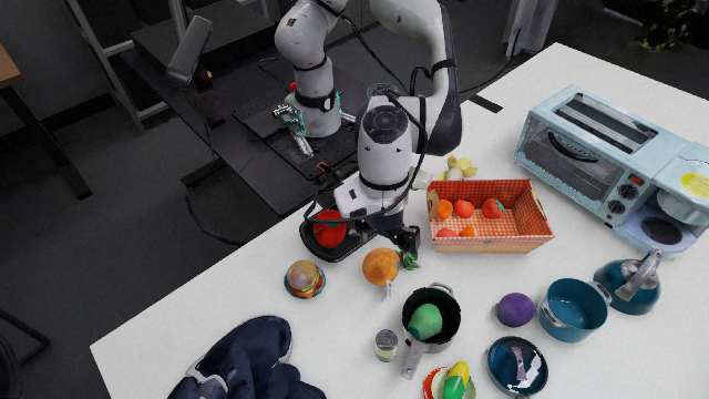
Is the teal toy kettle at pixel [638, 299] less than 200 cm out from the lens? yep
What is the depth value of the teal pot at pixel [587, 307]? A rough figure will do. ~86 cm
Can you tell how far the spot at pixel [267, 143] is from the camera? A rough figure will do. ~131 cm
What is the depth value of the green plush pear at pixel [427, 327]? A rough figure will do. ~81 cm
Give me the range from the camera to the light blue toaster oven at pixel [649, 200]. A rough figure will do. ~100 cm
The black pot at pixel [448, 316] — depth? A rough figure will do. ~87 cm
Guess how far the spot at pixel [2, 300] is from the lens. A rough figure will do. ~179 cm
